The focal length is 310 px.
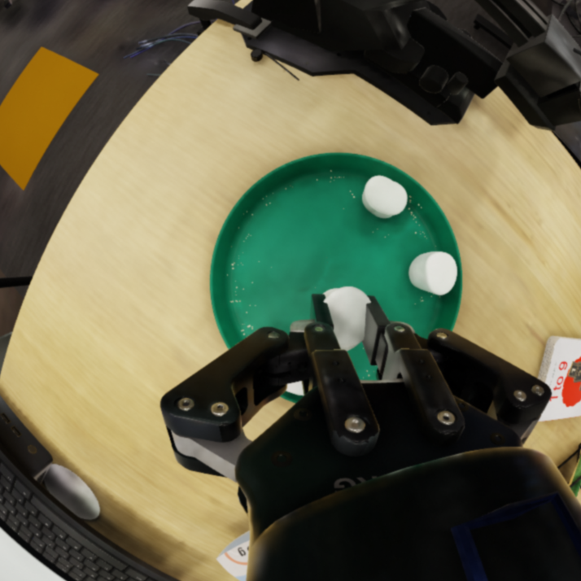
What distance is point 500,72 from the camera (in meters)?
0.15

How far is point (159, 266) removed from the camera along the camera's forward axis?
23.1 centimetres

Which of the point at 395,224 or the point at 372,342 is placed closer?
the point at 372,342

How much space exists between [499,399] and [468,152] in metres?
0.22

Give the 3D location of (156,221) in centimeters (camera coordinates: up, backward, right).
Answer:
(5.4, -22.8, -10.6)

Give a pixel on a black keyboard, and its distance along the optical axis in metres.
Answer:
(39,506), 0.185 metres

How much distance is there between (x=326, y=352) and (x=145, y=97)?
0.26 m

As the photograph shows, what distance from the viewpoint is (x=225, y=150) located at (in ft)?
0.73

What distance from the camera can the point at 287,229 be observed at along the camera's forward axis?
0.735 ft

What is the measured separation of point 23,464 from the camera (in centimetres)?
20.5

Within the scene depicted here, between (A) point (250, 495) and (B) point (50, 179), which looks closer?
(A) point (250, 495)

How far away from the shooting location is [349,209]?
0.732 ft

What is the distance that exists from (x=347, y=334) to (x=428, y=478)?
0.12 metres

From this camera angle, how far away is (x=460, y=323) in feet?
0.77

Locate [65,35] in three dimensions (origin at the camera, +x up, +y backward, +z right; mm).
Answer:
(1256, -879, -1106)

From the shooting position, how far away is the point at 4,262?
0.97m

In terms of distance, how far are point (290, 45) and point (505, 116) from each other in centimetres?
21.3

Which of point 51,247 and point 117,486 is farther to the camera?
point 117,486
